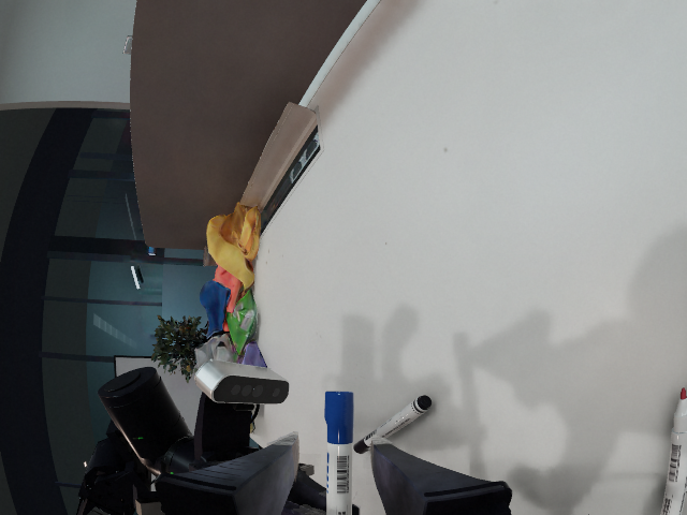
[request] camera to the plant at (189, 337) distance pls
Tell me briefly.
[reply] It's about 0.838 m away.
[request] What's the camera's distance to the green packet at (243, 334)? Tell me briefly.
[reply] Roughly 0.701 m from the viewpoint.
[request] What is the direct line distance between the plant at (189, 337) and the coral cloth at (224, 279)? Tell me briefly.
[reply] About 0.256 m.
